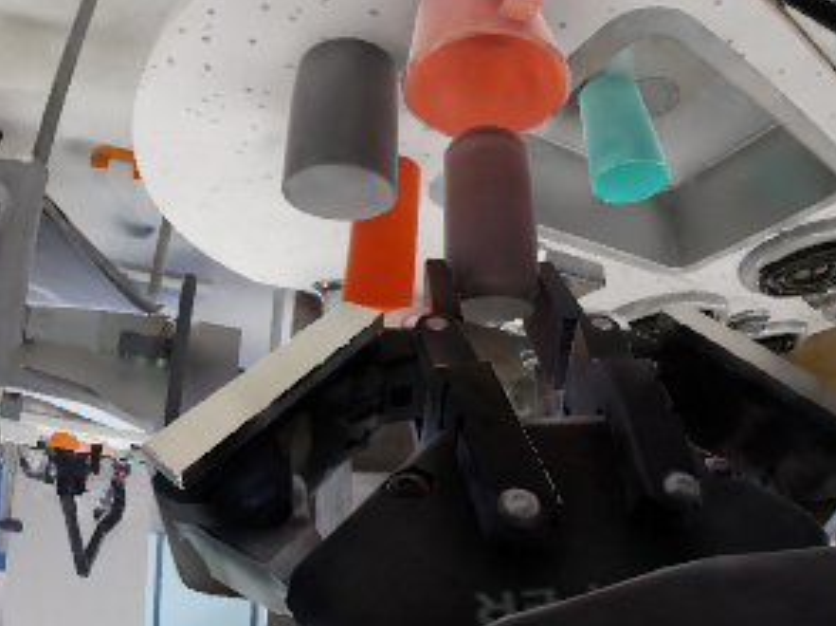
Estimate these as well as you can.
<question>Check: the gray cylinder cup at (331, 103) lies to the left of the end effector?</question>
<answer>Yes.</answer>
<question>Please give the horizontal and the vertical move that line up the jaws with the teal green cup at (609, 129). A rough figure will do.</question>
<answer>Right by 4 inches; up by 1 inch.</answer>
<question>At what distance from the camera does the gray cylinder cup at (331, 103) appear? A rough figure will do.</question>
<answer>8 inches.</answer>
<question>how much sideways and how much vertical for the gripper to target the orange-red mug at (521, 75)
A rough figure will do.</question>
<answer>Right by 1 inch; up by 2 inches.</answer>
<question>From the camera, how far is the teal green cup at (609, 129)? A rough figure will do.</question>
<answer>12 inches.</answer>
